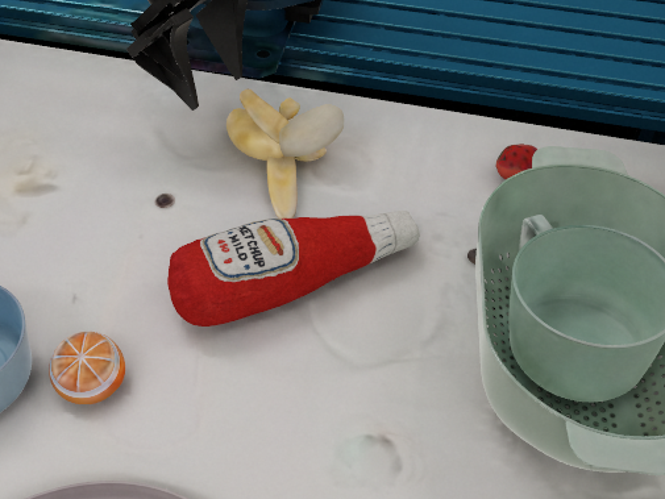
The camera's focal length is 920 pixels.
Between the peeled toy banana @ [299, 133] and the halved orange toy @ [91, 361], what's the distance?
Roughly 0.301m in a straight line.
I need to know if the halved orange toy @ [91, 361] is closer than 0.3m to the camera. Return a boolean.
false
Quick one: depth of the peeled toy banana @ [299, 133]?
Estimated at 0.878m.
